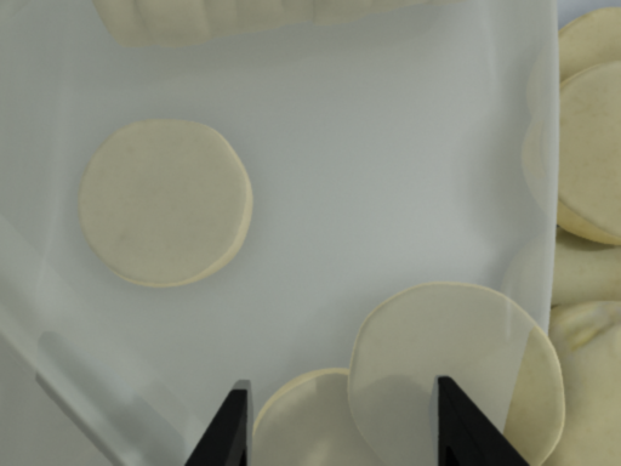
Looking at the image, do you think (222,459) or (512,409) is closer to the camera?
(222,459)

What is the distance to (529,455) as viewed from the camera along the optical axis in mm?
109

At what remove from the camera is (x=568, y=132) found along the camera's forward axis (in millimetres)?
132

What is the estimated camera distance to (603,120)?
13.2 cm

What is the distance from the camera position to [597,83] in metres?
0.134

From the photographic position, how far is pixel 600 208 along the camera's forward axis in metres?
0.129

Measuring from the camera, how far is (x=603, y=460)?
0.120 m

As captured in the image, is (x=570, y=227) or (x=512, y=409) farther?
(x=570, y=227)

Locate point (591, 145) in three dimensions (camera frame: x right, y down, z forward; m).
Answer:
(0.078, -0.024, 0.132)

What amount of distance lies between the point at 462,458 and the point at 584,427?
0.051m

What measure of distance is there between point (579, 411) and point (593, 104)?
8.3cm

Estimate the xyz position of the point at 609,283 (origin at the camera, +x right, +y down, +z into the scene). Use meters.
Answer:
(0.088, 0.015, 0.139)

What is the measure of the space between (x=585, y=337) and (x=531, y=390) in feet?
0.085

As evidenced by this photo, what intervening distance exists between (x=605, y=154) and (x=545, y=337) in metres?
0.056

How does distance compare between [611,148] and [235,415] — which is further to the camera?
[611,148]

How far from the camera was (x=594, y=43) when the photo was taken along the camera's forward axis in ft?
0.488

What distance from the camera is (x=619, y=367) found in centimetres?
12.3
